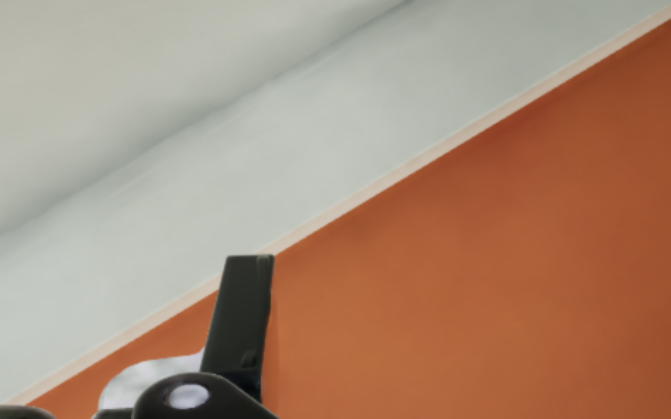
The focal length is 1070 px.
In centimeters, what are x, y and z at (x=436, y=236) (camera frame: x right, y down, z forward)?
(5.6, 1.5, 59.3)

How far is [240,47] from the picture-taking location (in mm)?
629

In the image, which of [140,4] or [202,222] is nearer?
[140,4]

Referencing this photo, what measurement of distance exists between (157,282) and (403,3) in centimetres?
23.0

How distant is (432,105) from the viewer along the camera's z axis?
0.62 m

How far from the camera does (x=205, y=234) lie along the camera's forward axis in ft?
2.00

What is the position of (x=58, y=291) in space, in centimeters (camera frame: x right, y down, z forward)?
(-15.8, 4.7, 61.3)

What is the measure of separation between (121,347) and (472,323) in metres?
0.20

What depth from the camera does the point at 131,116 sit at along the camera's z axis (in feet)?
2.05

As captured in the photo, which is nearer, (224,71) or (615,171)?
(615,171)

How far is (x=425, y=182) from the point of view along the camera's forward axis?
2.012 feet

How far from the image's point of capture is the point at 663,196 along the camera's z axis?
57.5cm

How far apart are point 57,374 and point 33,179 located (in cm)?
11.6

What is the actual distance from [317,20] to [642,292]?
0.812ft

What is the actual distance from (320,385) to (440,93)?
18.5cm

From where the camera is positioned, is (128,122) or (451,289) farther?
(128,122)

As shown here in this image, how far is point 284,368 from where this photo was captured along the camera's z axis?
572 mm

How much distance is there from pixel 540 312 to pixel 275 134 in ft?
0.62

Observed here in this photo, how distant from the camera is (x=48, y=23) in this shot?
0.55 metres

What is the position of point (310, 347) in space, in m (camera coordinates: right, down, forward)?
(-0.013, 0.074, 0.575)

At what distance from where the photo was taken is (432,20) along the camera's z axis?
2.148ft
